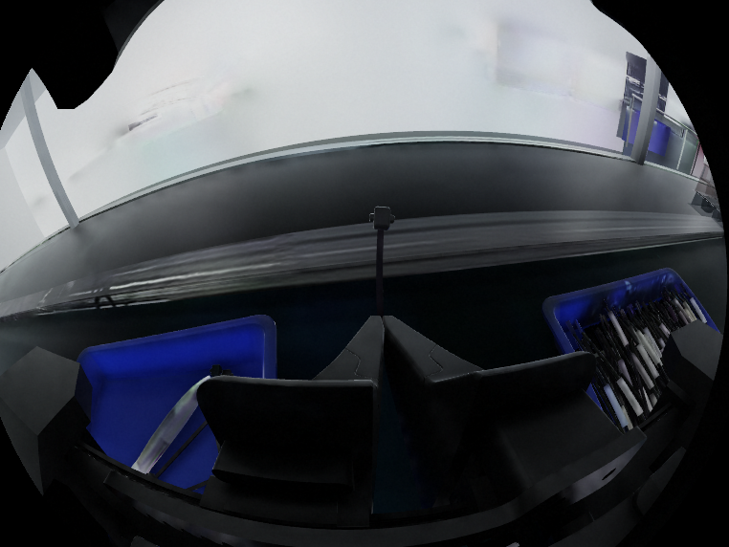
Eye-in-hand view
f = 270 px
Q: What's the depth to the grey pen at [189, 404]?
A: ~14.0 centimeters
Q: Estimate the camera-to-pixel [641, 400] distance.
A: ~9.1 centimeters
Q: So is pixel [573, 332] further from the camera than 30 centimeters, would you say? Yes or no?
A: no
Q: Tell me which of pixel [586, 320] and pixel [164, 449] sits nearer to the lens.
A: pixel [164, 449]
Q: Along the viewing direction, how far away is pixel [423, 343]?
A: ~7.6 centimeters
